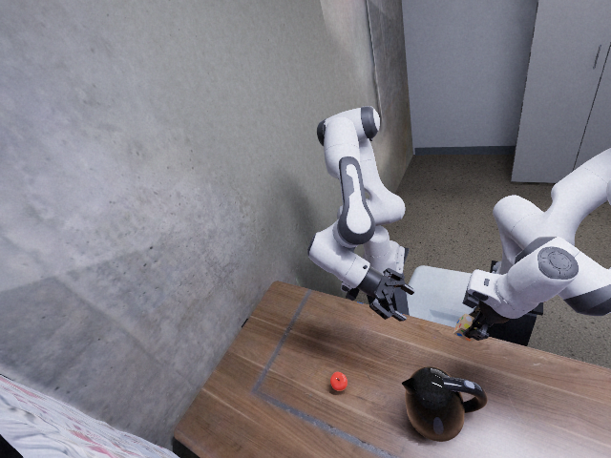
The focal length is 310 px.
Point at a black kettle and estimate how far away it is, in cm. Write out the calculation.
Position in the image: (447, 411)
Opposite edges: (412, 374), (463, 422)
Apparent size = sqrt((463 - 412)^2 + (422 - 374)^2) = 70 px
Physical size: about 19.5 cm
Depth = focal length * physical size / apparent size = 310 * 19.5 / 70 = 86.4 cm
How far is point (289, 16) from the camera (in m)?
1.427
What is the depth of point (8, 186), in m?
0.687
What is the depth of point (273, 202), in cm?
149.2
